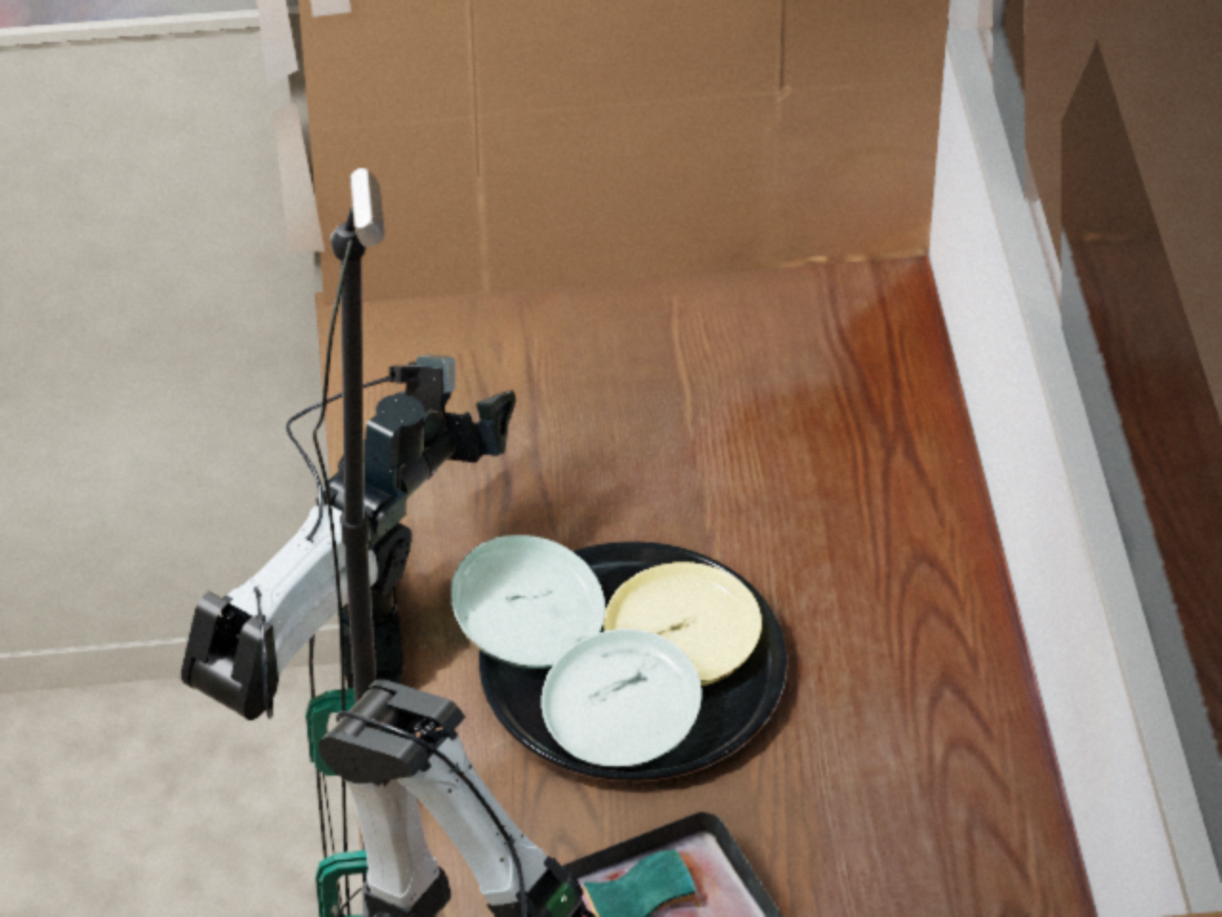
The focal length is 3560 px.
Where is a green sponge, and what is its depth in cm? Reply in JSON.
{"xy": [676, 883], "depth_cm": 393.5}
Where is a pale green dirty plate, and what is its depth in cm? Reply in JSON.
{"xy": [644, 686], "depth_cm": 413.7}
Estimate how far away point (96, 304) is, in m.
4.604
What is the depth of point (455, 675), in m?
4.183
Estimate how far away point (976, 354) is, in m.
4.392
